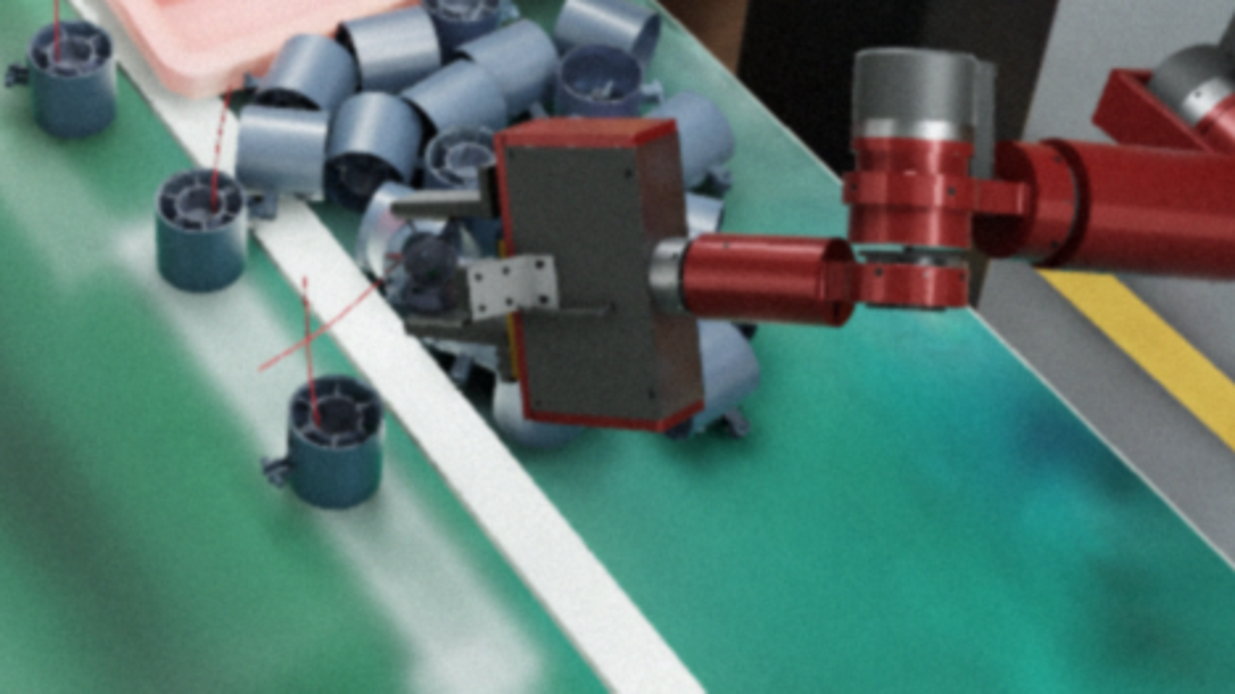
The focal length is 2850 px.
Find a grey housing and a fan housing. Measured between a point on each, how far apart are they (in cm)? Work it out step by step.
Grey housing: pixel (442, 288), depth ≈ 151.2 cm
Fan housing: pixel (191, 267), depth ≈ 166.3 cm
Offset across the image ≈ 14.6 cm
Depth offset = 166.3 − 151.2 = 15.1 cm
Distance = √(offset across the image² + depth offset²) = √(14.6² + 15.1²) = 21.0 cm
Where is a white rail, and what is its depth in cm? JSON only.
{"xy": [632, 671], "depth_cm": 149.0}
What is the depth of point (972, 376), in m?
1.658
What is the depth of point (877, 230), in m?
1.311
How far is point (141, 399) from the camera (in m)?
1.619
